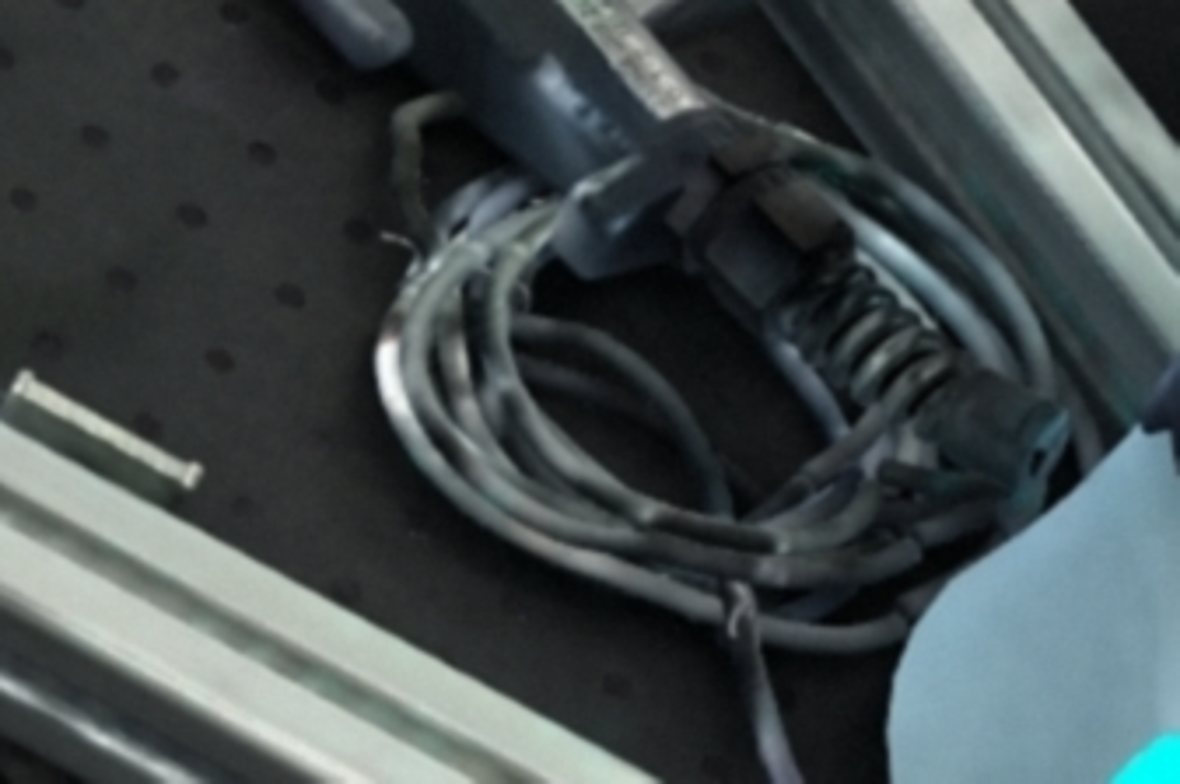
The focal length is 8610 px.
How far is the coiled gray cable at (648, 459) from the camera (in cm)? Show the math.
Physical size ≈ 12.1 cm
Edges: (399, 296), (906, 629)
Size in the image = √((906 − 399)² + (629 − 296)²) = 607 px
Depth = focal length × physical size ÷ size in the image = 8610 × 12.1 ÷ 607 = 171.6 cm
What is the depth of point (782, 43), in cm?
181.2
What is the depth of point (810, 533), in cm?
168.9
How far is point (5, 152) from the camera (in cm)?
172.1
